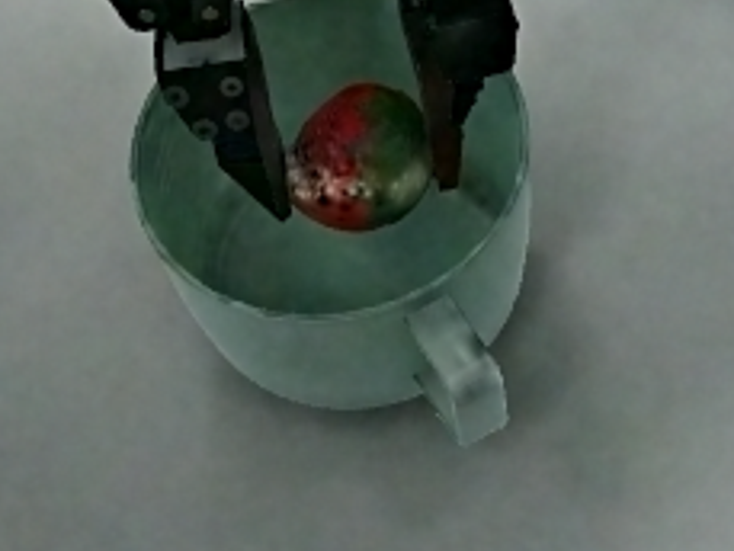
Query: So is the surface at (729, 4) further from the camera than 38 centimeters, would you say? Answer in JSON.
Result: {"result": true}
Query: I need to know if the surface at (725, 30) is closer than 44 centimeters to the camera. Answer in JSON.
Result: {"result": false}
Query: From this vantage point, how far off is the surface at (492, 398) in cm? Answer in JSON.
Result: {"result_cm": 69.1}
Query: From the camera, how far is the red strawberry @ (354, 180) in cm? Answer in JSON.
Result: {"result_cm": 67.7}
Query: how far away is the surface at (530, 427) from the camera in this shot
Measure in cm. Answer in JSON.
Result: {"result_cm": 75.2}
